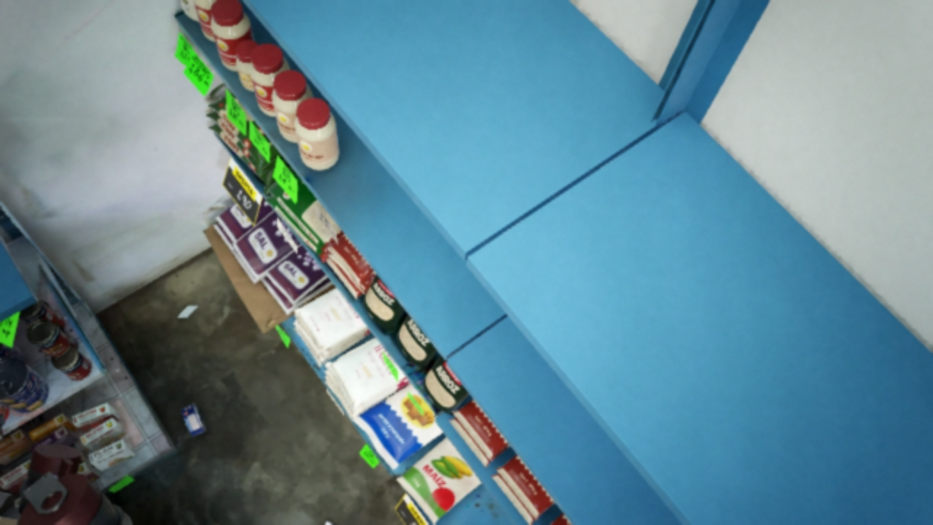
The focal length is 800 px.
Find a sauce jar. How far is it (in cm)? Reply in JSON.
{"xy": [322, 130], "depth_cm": 144.4}
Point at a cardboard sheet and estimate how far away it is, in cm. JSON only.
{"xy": [258, 301], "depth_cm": 228.7}
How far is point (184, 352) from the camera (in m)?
2.39
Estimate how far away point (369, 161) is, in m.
1.57
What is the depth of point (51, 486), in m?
1.05
